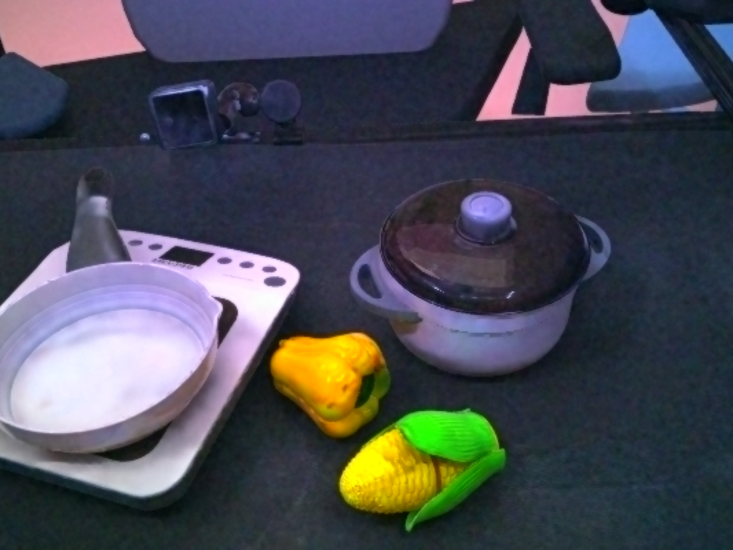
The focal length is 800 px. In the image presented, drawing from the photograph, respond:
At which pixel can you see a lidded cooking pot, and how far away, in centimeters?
(420, 336), 43.5 centimeters

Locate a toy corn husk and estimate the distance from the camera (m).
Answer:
(475, 440), 0.372 m

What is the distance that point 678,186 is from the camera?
0.577m

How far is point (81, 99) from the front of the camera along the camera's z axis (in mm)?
1149

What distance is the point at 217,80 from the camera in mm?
1178

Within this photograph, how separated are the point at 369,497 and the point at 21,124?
0.829 meters

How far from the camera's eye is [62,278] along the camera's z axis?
428 mm

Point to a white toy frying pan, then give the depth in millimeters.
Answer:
(46, 378), 409 millimeters

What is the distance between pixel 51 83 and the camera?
42.45 inches

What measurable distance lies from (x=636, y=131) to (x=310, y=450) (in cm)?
38.0

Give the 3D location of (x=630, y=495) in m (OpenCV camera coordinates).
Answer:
(0.128, 0.107, 0.390)

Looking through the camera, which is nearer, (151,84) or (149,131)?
(149,131)

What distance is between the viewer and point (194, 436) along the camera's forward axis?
38.4 centimetres

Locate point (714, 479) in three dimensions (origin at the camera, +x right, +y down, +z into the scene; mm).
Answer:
(172, 101, 396)

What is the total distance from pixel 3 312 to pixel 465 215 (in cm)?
24.2

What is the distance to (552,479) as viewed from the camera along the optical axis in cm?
39.9

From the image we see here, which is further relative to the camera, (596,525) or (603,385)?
(603,385)

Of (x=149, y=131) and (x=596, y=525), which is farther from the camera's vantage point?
(x=149, y=131)

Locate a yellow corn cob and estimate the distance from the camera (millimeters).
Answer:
(376, 480), 357 millimeters

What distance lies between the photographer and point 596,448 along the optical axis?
0.411m

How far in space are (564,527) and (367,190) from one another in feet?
0.950
